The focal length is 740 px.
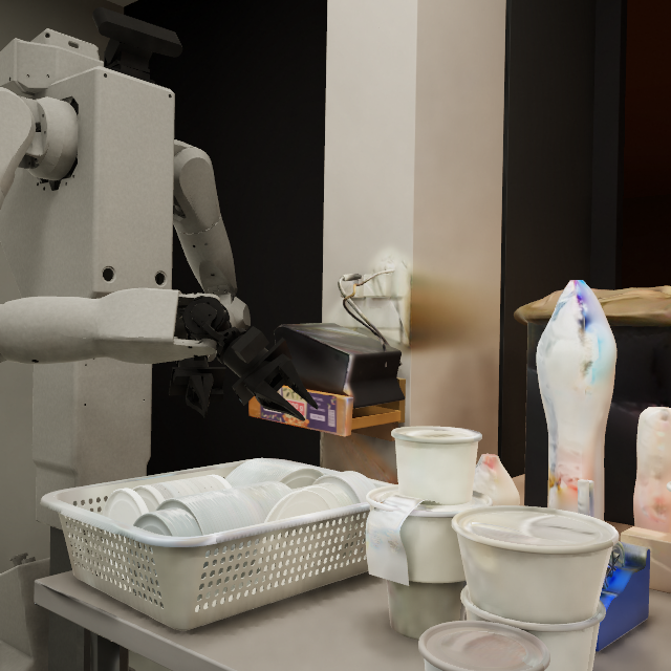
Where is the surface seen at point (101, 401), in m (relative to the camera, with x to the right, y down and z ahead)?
(-0.460, 0.129, 1.455)

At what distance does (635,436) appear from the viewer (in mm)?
1274

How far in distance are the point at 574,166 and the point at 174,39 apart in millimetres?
1062

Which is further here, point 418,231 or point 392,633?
point 418,231

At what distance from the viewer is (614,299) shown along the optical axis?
1272mm

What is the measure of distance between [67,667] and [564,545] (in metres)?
1.179

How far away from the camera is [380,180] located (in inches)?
55.68

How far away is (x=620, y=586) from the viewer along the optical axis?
2.834ft

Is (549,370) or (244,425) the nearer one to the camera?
(549,370)

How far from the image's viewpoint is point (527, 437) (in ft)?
4.604

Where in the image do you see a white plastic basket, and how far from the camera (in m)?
(181, 564), 0.825 m

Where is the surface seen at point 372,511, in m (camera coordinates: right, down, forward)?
(0.042, 0.200, 0.846)

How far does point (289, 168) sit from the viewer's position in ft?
9.107

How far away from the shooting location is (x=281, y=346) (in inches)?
42.44

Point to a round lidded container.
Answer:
(556,567)

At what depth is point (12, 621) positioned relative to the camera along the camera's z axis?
1644 mm

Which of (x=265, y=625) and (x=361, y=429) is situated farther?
(x=361, y=429)

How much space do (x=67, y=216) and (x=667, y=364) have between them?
112.2 cm

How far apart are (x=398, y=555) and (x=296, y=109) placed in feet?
7.346
